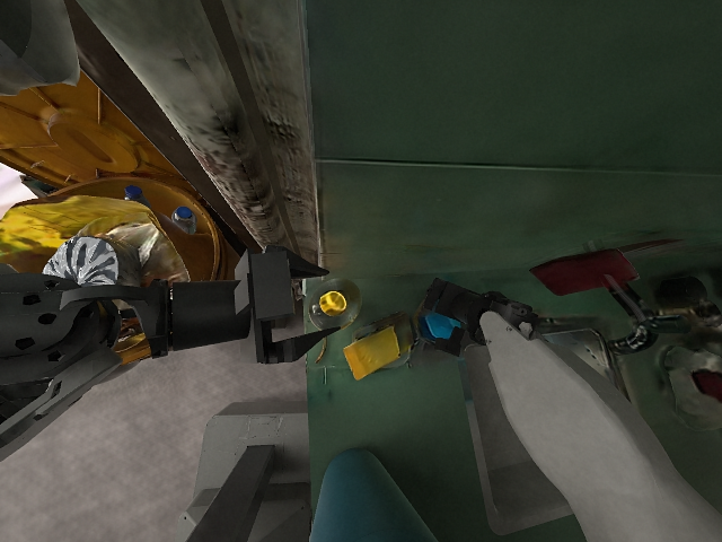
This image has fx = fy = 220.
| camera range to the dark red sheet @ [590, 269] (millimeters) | 359 |
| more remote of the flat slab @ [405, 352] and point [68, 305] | flat slab @ [405, 352] |
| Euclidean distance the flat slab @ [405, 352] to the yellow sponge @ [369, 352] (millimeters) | 91 |
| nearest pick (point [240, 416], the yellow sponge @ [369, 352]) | yellow sponge @ [369, 352] |
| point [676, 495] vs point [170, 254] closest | point [676, 495] |
